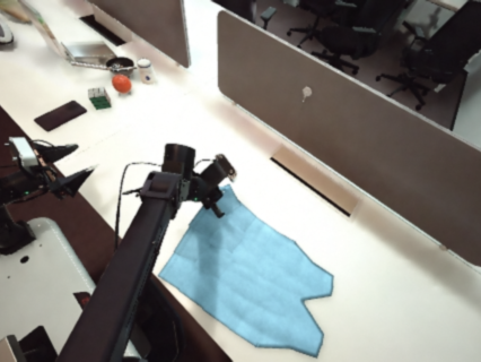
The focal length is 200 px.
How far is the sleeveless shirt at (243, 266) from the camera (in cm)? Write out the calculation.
Actual size ≈ 45.2 cm
Endpoints: (188, 226), (317, 322)
Apparent size = √((317 − 188)² + (322 − 226)²) = 161 px
Distance from the camera = focal length × actual size / apparent size = 200 × 45.2 / 161 = 56.1 cm
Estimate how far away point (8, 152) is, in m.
1.499
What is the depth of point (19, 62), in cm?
91.4
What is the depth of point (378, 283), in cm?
62.7
